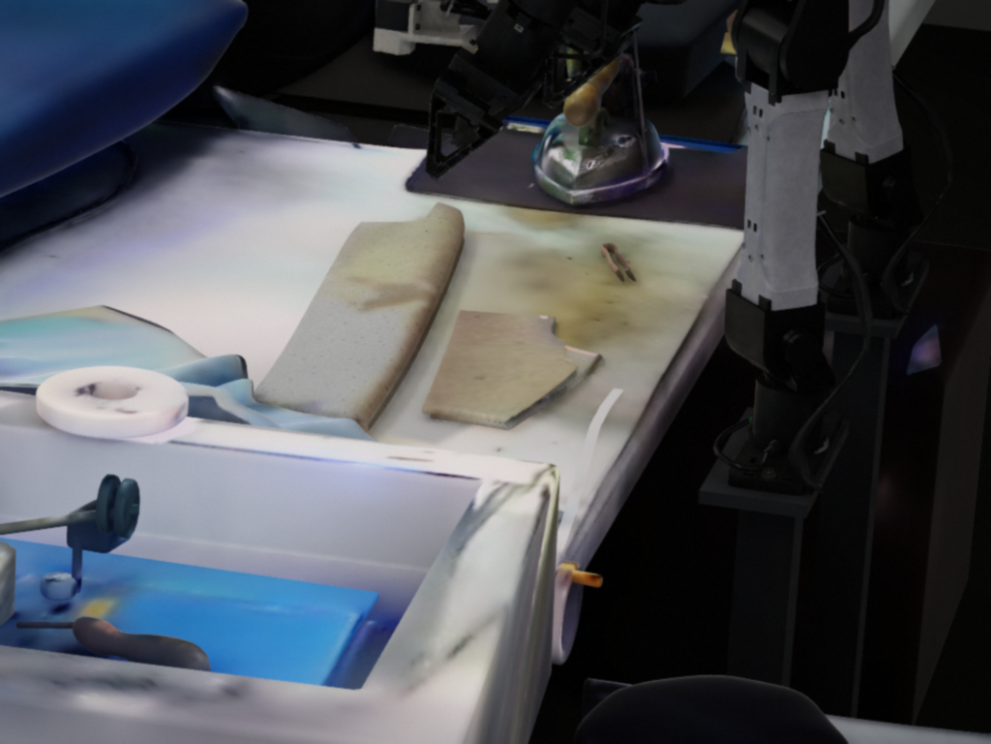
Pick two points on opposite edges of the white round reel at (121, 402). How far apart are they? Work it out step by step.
Physical span ~ 12.0 cm
Endpoints: (36, 402), (188, 402)
Apparent span = 188 - 36 = 152 px
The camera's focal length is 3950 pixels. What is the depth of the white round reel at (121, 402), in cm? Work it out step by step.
Distance from the camera = focal length * physical span / apparent span = 3950 * 12.0 / 152 = 311.8 cm
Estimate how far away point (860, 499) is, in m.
4.00
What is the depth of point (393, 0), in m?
3.26
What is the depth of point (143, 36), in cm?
414.3
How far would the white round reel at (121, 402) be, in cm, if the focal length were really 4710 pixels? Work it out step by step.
Distance from the camera = focal length * physical span / apparent span = 4710 * 12.0 / 152 = 371.8 cm
